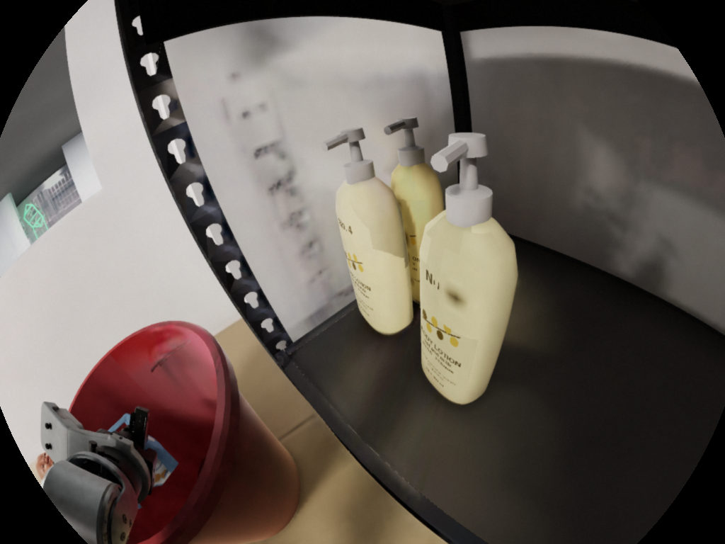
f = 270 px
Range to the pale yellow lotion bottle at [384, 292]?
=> About 24.1 centimeters from the camera.
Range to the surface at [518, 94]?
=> About 32.6 centimeters from the camera.
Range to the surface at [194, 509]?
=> About 11.2 centimeters from the camera.
